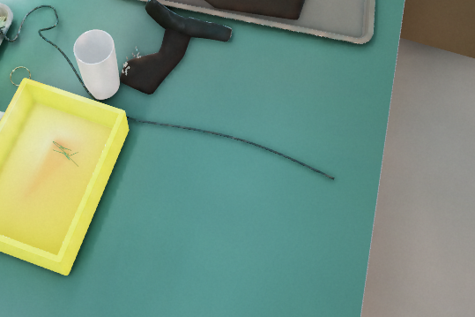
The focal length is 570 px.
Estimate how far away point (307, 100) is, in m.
1.18
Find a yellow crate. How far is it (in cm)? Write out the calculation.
Location: (63, 187)
Opposite edges: (6, 253), (73, 93)
Span in pixels = sqrt((73 - 6)**2 + (253 - 93)**2) = 173 px
True span ~ 31.0 cm
Depth = focal length * true span / span in pixels = 570 * 31.0 / 173 = 102.1 cm
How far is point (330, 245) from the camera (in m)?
1.05
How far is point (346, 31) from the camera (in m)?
1.25
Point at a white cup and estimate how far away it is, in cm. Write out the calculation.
Location: (101, 49)
Opposite edges: (78, 67), (117, 61)
Span in pixels = sqrt((117 - 78)**2 + (67 - 61)**2) = 39 px
True span ~ 7.4 cm
Depth = focal length * true span / span in pixels = 570 * 7.4 / 39 = 108.2 cm
